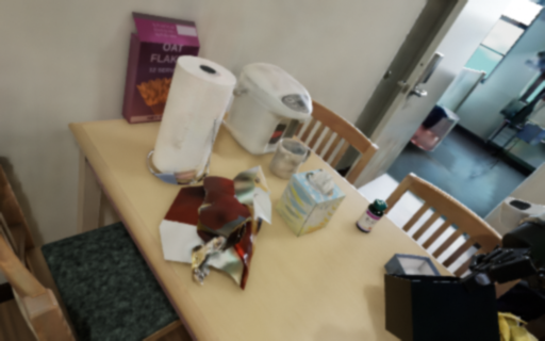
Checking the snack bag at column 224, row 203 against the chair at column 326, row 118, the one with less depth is the snack bag.
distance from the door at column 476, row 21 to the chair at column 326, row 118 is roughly 1.334 m
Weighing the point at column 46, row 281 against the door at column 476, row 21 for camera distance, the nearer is the point at column 46, row 281.
